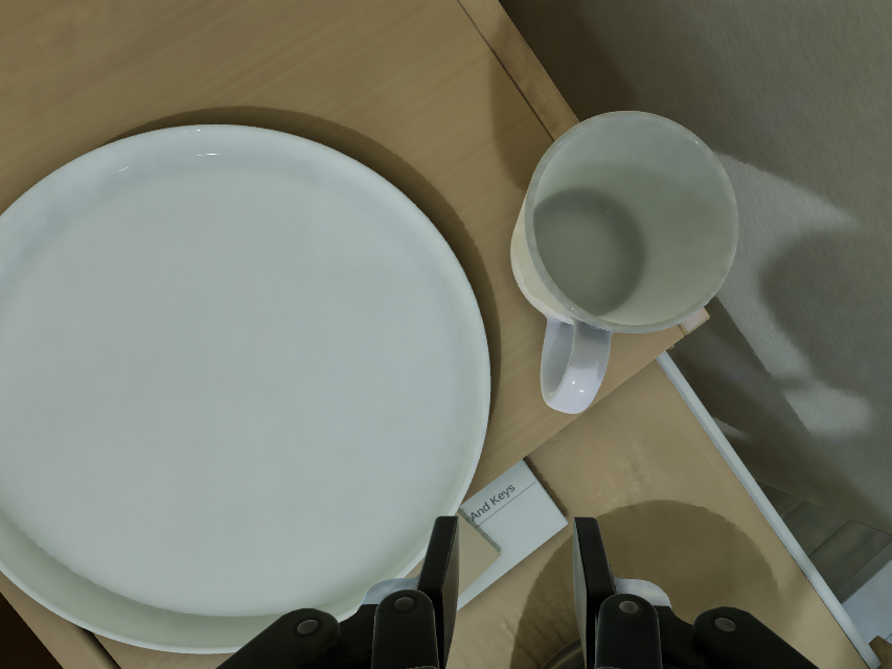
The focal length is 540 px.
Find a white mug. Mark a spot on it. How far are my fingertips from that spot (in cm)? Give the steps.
Where the fingertips would meet: pixel (515, 546), depth ≈ 16.0 cm
White mug: pixel (633, 230), depth ≈ 31.1 cm
Forward = object depth - fingertip depth = 31.1 - 16.0 = 15.1 cm
Right of the fingertips ≈ 6.8 cm
Down from the fingertips ≈ -12.2 cm
Distance = √(forward² + right² + down²) = √(15.1² + 6.8² + (-12.2)²) = 20.6 cm
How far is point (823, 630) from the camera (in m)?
0.378
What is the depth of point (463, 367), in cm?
30.1
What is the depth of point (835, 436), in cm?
49.6
